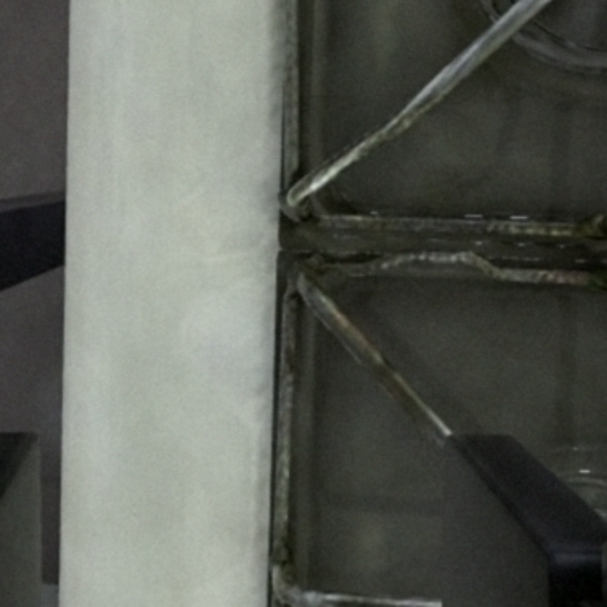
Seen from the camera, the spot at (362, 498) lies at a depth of 43.2 cm.
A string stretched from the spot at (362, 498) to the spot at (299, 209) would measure 11.7 cm.
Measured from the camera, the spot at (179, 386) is 40.8 cm away.
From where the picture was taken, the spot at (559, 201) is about 41.4 cm away.
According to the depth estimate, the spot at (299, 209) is 38.2 cm from the camera.
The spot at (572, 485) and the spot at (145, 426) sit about 15.2 cm from each other.
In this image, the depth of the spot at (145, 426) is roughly 40.7 cm.
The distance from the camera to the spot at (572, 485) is 41.7 cm.
